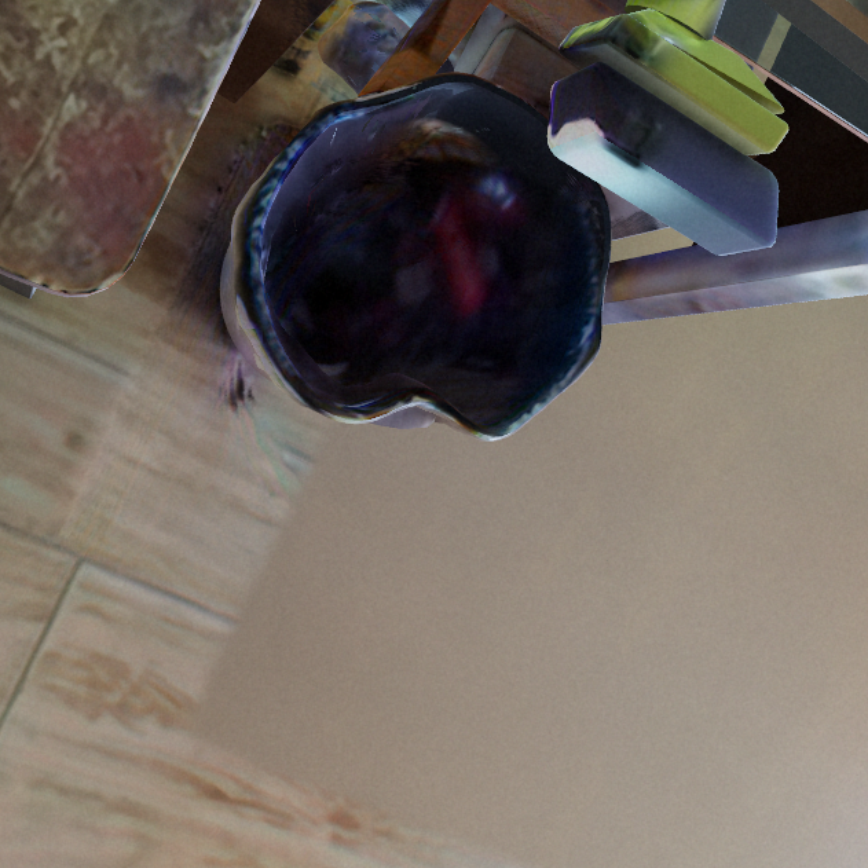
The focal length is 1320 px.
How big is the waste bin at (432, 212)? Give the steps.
True size ≈ 27.7 cm
Edges: (231, 224), (607, 274)
Size in pixels = √((607 − 231)² + (274 − 224)²) = 379 px
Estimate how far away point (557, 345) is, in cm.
101.9
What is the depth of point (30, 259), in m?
0.700
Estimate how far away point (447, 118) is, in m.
1.001
